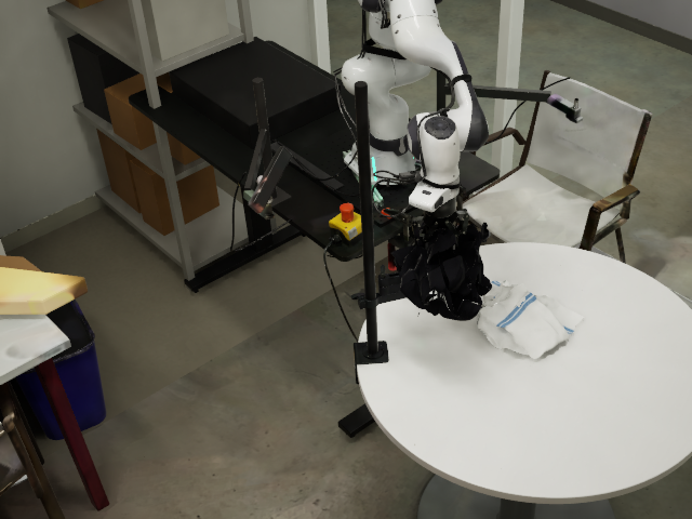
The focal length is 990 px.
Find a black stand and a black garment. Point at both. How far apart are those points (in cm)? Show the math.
Black stand: pixel (360, 121), depth ≈ 208.2 cm
Black garment: pixel (449, 292), depth ≈ 225.5 cm
Difference across the image ≈ 41.8 cm
Depth difference = 225.5 - 208.2 = 17.3 cm
Straight-line distance = sqrt(difference across the image^2 + depth difference^2) = sqrt(41.8^2 + 17.3^2) = 45.2 cm
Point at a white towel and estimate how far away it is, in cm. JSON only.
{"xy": [548, 319], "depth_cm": 253.1}
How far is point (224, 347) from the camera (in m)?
3.58
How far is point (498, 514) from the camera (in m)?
2.95
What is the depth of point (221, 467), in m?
3.15
